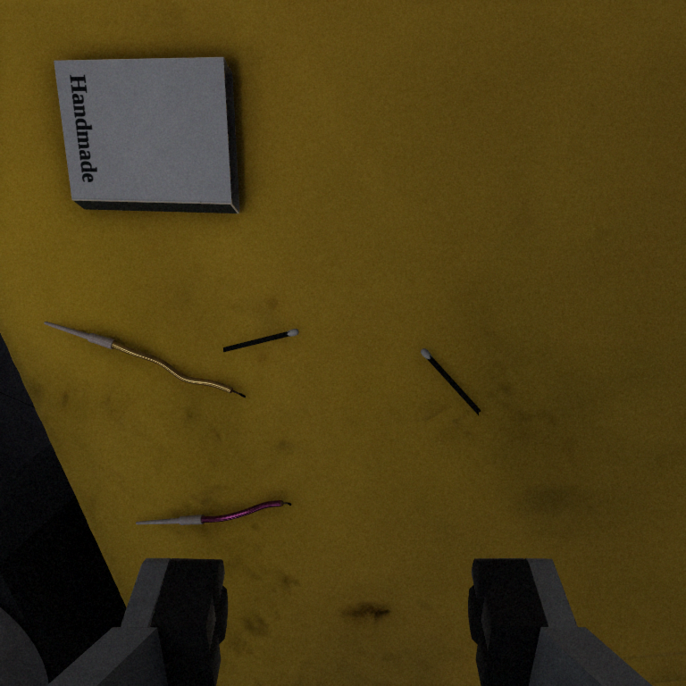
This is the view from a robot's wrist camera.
> The white matchbox at (135, 112) or the purple candle at (276, 503): which one is farther away from the camera?
The purple candle
> Measure the width of the white matchbox at (135, 112) from the image. (in m)
0.085 m
